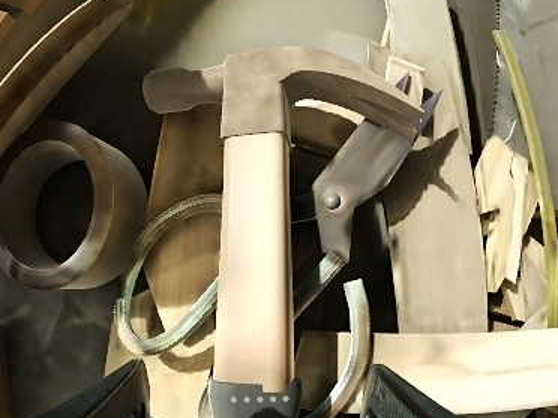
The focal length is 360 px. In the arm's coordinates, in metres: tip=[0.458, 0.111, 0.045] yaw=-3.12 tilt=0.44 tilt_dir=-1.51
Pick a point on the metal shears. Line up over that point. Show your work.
Metal shears: pixel (363, 149)
Going straight down, the gripper lands at: (256, 346)
Error right in the picture ≈ 0.052 m
Error up in the picture ≈ 0.088 m
Picture right, in the arm's axes = (cos(yaw), sin(yaw)) = (cos(-3.12), sin(-3.12)) = (-1.000, -0.022)
Picture up, in the arm's axes = (-sin(yaw), cos(yaw)) = (0.022, -1.000)
Move = error right × picture right + error up × picture up = 0.052 × (-1.000, -0.022) + 0.088 × (0.022, -1.000) = (-0.050, -0.089) m
New position = tip + move = (0.458, 0.111) + (-0.050, -0.089) = (0.408, 0.022) m
Length of the move = √((-0.050)² + (-0.089)²) = 0.102 m
Lined up to begin with (within 0.02 m)? 0.102 ≥ 0.02, so no
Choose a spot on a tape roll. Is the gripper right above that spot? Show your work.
Tape roll: pixel (107, 241)
Going straight down, the gripper lands at: (256, 346)
Error right in the picture ≈ -0.080 m
Error up in the picture ≈ 0.040 m
Picture right, in the arm's axes = (cos(yaw), sin(yaw)) = (cos(-3.12), sin(-3.12)) = (-1.000, -0.022)
Picture up, in the arm's axes = (-sin(yaw), cos(yaw)) = (0.022, -1.000)
Move = error right × picture right + error up × picture up = -0.080 × (-1.000, -0.022) + 0.040 × (0.022, -1.000) = (0.081, -0.038) m
New position = tip + move = (0.458, 0.111) + (0.081, -0.038) = (0.539, 0.073) m
Length of the move = √(0.081² + (-0.038)²) = 0.089 m
Lined up (within 0.02 m)? 0.089 ≥ 0.02, so no
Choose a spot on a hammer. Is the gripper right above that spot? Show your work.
Hammer: pixel (252, 194)
Going straight down, the gripper lands at: (256, 346)
Error right in the picture ≈ -0.003 m
Error up in the picture ≈ 0.060 m
Picture right, in the arm's axes = (cos(yaw), sin(yaw)) = (cos(-3.12), sin(-3.12)) = (-1.000, -0.022)
Picture up, in the arm's axes = (-sin(yaw), cos(yaw)) = (0.022, -1.000)
Move = error right × picture right + error up × picture up = -0.003 × (-1.000, -0.022) + 0.060 × (0.022, -1.000) = (0.004, -0.060) m
New position = tip + move = (0.458, 0.111) + (0.004, -0.060) = (0.462, 0.051) m
Length of the move = √(0.004² + (-0.060)²) = 0.060 m
Lined up (within 0.02 m)? 0.060 ≥ 0.02, so no
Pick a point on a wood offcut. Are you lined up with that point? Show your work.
Wood offcut: pixel (410, 29)
Going straight down, the gripper lands at: (256, 346)
Error right in the picture ≈ 0.104 m
Error up in the picture ≈ 0.188 m
Picture right, in the arm's axes = (cos(yaw), sin(yaw)) = (cos(-3.12), sin(-3.12)) = (-1.000, -0.022)
Picture up, in the arm's axes = (-sin(yaw), cos(yaw)) = (0.022, -1.000)
Move = error right × picture right + error up × picture up = 0.104 × (-1.000, -0.022) + 0.188 × (0.022, -1.000) = (-0.100, -0.190) m
New position = tip + move = (0.458, 0.111) + (-0.100, -0.190) = (0.358, -0.079) m
Length of the move = √((-0.100)² + (-0.190)²) = 0.215 m
Lined up (within 0.02 m)? 0.215 ≥ 0.02, so no
